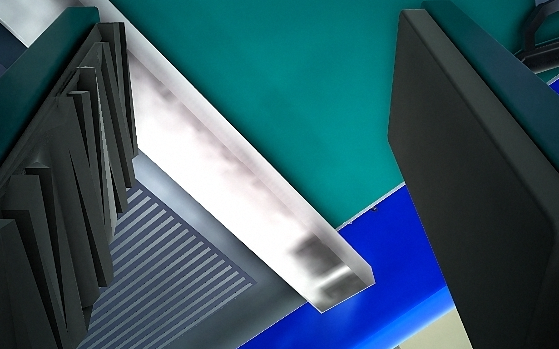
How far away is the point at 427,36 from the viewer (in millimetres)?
71

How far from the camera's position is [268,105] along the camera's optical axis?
0.12 m

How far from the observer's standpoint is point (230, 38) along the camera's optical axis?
4.25 inches

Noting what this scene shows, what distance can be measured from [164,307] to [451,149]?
0.09m

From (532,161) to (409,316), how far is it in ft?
0.94

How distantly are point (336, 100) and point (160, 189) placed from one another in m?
0.04

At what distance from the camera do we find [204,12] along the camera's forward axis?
106 millimetres

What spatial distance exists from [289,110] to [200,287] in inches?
1.61

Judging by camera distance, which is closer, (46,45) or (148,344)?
(46,45)

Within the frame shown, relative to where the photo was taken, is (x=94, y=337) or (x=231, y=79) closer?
(x=231, y=79)

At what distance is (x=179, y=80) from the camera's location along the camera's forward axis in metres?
0.11

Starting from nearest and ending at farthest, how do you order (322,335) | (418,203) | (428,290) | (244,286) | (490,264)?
(490,264) → (418,203) → (244,286) → (428,290) → (322,335)

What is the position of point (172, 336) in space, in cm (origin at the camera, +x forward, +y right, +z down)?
(13.5, -2.3, 3.4)

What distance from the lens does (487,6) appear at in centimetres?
10.7

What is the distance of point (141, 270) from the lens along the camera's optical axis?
0.410 feet

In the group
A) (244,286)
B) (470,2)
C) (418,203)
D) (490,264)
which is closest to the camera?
(490,264)

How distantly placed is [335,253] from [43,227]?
81mm

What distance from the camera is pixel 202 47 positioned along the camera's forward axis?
109mm

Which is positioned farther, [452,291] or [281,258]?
[281,258]

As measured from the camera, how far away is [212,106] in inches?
4.39

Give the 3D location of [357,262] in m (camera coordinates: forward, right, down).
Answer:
(0.126, 0.016, 0.018)

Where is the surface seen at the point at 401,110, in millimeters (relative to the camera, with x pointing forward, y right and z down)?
(81, 16, -8)

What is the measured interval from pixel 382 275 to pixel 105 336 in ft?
0.76
